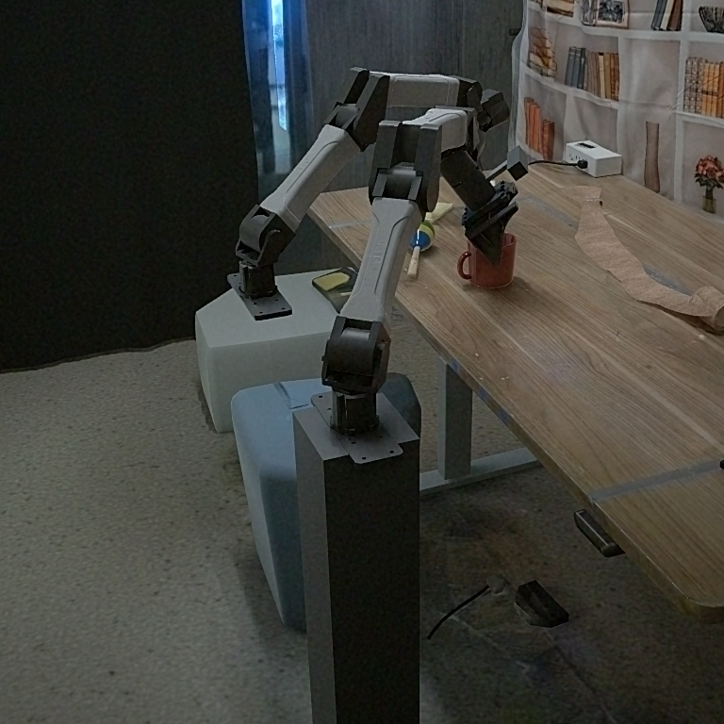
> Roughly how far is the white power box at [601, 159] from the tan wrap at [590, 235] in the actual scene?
0.38m
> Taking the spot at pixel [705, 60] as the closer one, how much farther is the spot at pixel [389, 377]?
0.38m
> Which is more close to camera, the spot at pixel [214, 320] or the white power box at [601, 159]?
the white power box at [601, 159]
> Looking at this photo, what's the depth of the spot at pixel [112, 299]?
3.51m
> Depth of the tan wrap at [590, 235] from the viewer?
2.10m
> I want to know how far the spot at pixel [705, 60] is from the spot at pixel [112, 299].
2.12m
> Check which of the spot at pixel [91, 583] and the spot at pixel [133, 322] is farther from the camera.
the spot at pixel [133, 322]
